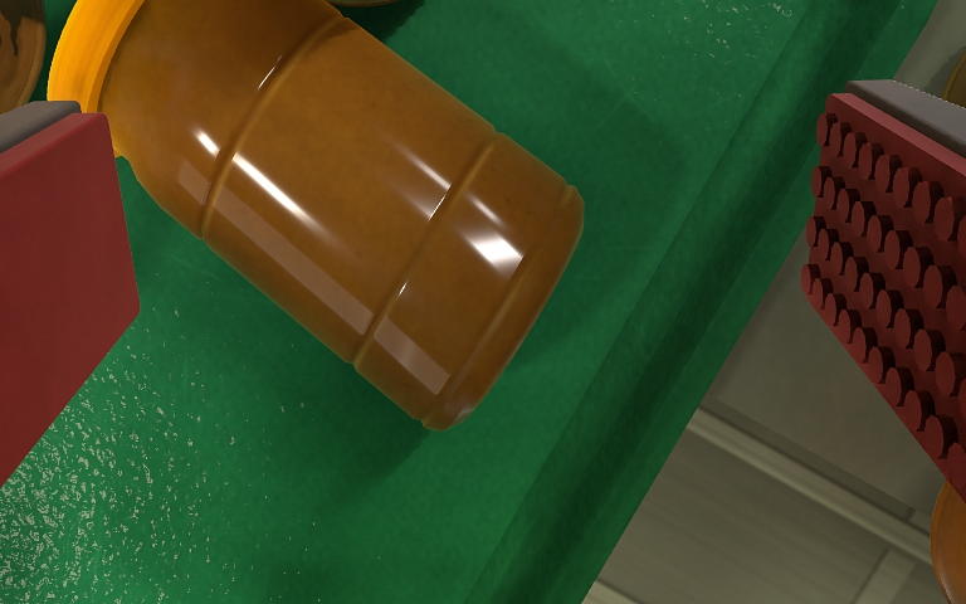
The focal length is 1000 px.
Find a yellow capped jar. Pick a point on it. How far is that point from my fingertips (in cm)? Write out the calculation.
Where the fingertips would meet: pixel (465, 189), depth: about 10.6 cm
Yellow capped jar: pixel (351, 190), depth: about 19.7 cm
Forward = object depth - fingertip depth = 19.7 - 10.6 = 9.1 cm
Right of the fingertips: about -2.4 cm
Down from the fingertips: about -1.0 cm
Distance = sqrt(forward^2 + right^2 + down^2) = sqrt(9.1^2 + (-2.4)^2 + (-1.0)^2) = 9.5 cm
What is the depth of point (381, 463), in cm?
26.2
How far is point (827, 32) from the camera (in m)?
0.24
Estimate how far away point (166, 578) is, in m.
0.27
